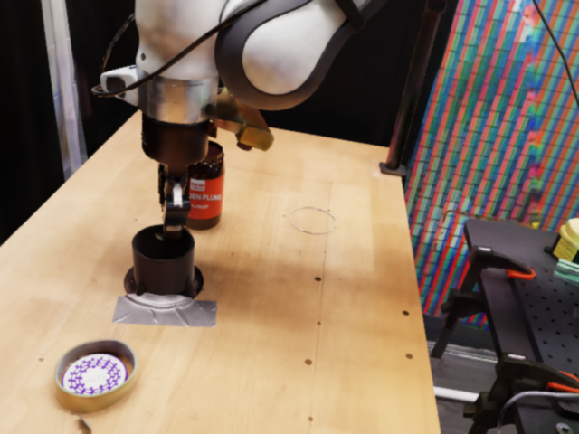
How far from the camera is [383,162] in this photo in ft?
3.68

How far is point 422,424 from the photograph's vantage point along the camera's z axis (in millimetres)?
570

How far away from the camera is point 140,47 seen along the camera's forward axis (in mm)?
528

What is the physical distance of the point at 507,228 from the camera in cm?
99.2

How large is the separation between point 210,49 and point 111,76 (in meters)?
0.12

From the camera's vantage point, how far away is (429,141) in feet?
4.73

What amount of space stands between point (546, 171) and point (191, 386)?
4.084 ft

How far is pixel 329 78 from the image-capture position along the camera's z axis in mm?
1245

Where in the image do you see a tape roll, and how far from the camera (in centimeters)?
(107,398), 52.3 centimeters

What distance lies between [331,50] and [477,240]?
60.5cm

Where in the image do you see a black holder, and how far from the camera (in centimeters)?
(175, 274), 65.8 centimeters

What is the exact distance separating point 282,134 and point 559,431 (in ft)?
2.59

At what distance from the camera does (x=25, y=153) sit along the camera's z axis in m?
1.21

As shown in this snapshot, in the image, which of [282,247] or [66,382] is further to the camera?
[282,247]

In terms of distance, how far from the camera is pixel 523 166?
4.755 ft

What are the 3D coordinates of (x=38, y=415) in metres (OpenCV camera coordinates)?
(-0.250, 0.197, 0.517)

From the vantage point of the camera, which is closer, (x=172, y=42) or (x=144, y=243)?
(x=172, y=42)

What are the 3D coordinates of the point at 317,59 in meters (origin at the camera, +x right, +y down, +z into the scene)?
(0.025, -0.136, 0.449)
